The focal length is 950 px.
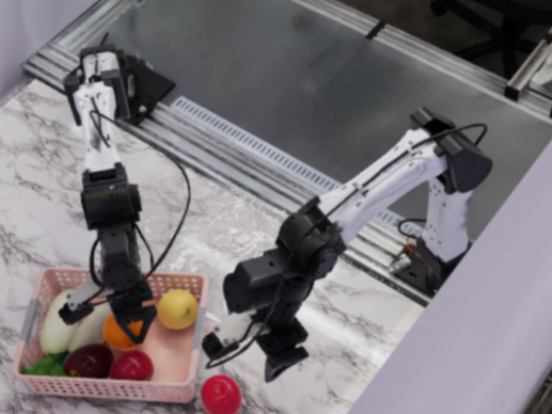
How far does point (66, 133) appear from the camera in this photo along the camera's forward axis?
75.99 inches

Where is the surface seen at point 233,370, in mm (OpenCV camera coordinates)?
(-72, 276, 1598)

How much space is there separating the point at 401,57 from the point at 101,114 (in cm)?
79.0

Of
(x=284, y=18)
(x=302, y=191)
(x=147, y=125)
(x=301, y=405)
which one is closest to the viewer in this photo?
(x=301, y=405)

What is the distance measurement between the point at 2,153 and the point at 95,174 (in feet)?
1.750

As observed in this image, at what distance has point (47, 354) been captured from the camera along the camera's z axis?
160.6 cm

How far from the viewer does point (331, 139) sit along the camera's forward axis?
189.6 centimetres

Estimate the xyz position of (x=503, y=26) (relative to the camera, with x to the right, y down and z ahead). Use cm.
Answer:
(68.2, -54.2, 287.6)

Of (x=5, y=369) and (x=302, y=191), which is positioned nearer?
(x=5, y=369)

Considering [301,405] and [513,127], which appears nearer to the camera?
[301,405]

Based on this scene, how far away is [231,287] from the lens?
1289 millimetres

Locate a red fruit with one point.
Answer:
[215,402]

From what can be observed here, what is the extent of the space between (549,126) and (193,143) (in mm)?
707

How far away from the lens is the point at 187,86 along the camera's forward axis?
199.7cm

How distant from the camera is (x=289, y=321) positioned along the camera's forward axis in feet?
4.493

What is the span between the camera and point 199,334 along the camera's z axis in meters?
1.539

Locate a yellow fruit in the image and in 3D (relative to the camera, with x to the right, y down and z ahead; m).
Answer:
(177, 306), at (-0.164, 0.167, 1.595)

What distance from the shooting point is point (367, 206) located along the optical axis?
127.8 cm
